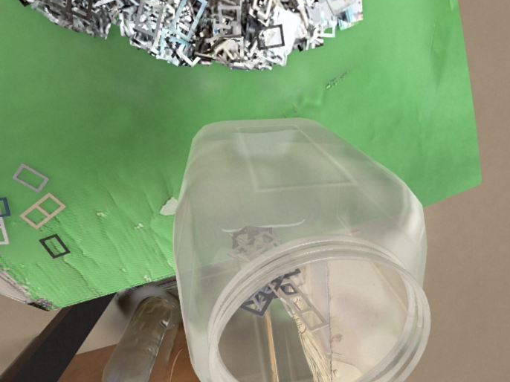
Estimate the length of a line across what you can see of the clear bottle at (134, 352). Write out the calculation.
Real size ≈ 8.4 cm
Opposite edges: (117, 343), (154, 362)
Size in pixels = √((154 - 117)² + (362 - 343)²) = 42 px
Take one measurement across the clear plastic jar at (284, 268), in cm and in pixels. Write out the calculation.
Real size ≈ 9.3 cm
Opposite edges: (175, 273), (425, 263)
Size in pixels = √((425 - 175)² + (273 - 263)²) = 250 px
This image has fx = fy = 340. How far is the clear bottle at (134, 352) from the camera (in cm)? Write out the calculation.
Distance = focal length · real size / size in pixels = 340 · 8.4 / 42 = 68.0 cm
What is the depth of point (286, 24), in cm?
23.9
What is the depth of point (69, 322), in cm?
48.8
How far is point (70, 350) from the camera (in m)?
0.46
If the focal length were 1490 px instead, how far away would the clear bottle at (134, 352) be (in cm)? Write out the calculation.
Distance = focal length · real size / size in pixels = 1490 · 8.4 / 42 = 298.0 cm
